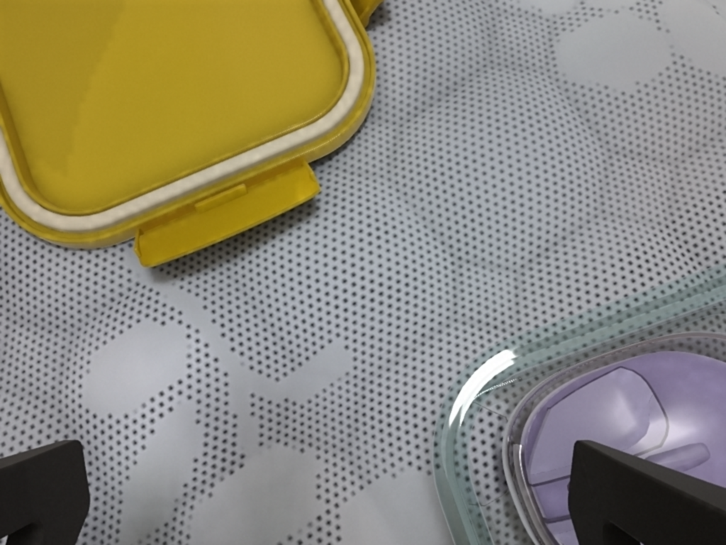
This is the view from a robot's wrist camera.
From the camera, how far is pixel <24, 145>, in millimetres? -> About 210 millimetres
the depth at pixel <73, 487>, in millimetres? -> About 100 millimetres
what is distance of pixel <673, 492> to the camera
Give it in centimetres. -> About 7.1 centimetres
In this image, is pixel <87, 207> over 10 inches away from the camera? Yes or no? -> No
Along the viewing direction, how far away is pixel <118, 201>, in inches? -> About 7.7 inches
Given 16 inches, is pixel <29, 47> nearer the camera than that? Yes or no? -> Yes
